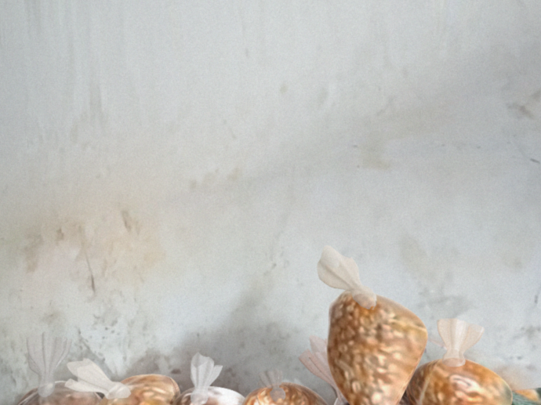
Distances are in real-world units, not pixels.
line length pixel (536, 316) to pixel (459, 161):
0.202m
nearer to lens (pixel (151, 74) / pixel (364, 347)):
Pixel (364, 347)
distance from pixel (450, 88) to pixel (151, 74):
0.449m
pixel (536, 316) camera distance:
0.477m
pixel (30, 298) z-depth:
0.747m
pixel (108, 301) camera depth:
0.685m
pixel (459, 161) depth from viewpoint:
0.512m
